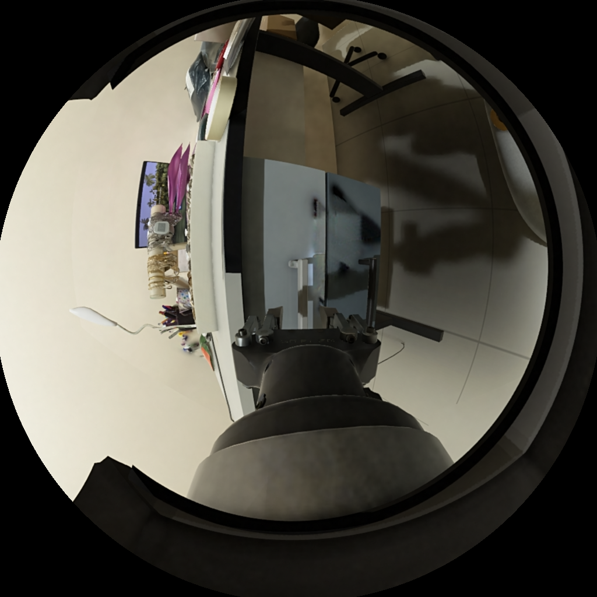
is the spot at (466, 370) further away than 1000mm from cam no
From the white desk lamp seen at (90, 316), how far is the beige ring tray seen at (201, 313)? Reply in plain English. It comes to 419mm.
Determine the distance from the spot at (293, 379) to the spot at (495, 361). Reply in plain English. Around 799mm.
Compared with the spot at (293, 379), is the spot at (495, 361) closer to the camera? no
What's the camera depth reading for the white desk lamp seen at (90, 316)? Reply in plain English. Depth: 356mm.
